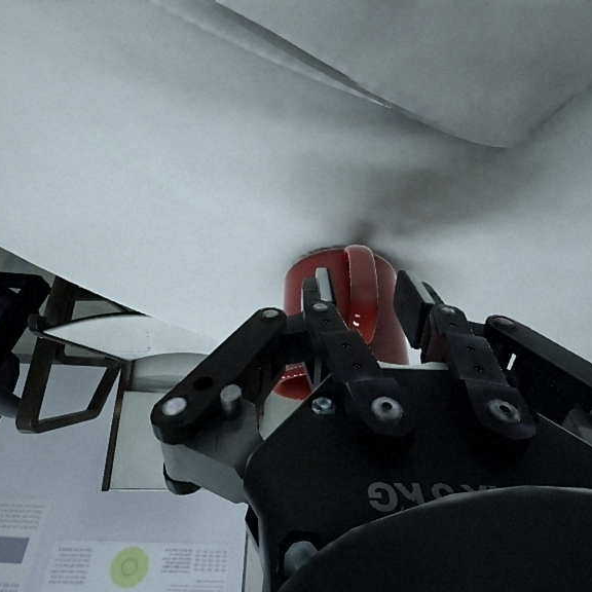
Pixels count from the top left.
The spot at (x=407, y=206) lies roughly 5.3 cm from the fingertips.
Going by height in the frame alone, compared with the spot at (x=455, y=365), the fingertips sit higher.
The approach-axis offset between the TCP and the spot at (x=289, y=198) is 2.8 cm.
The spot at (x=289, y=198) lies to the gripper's left.
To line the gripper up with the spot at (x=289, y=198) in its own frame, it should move 3.6 cm left and 3.9 cm up.
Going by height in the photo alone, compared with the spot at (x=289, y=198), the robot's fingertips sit lower.
